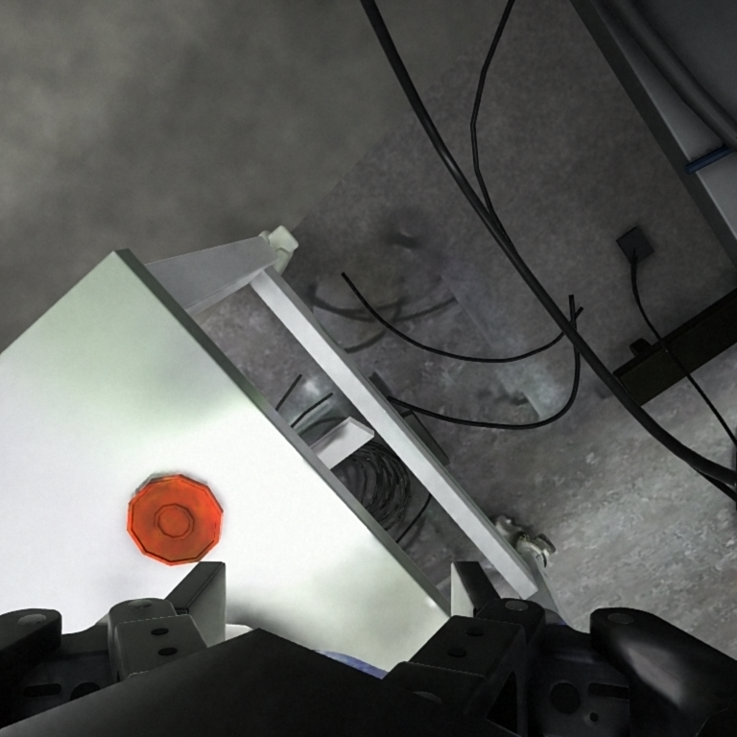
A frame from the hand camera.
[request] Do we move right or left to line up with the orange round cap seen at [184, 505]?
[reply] left
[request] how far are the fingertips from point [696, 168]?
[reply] 13.1 inches
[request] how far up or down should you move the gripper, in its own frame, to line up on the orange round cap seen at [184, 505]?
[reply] down: 0.8 inches
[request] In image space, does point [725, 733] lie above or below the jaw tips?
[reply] below
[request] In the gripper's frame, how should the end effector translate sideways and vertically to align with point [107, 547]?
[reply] left: 6.7 inches / down: 2.1 inches
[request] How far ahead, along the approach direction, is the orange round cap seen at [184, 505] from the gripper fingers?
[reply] 10.1 inches
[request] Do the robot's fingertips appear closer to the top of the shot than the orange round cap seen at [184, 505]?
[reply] no
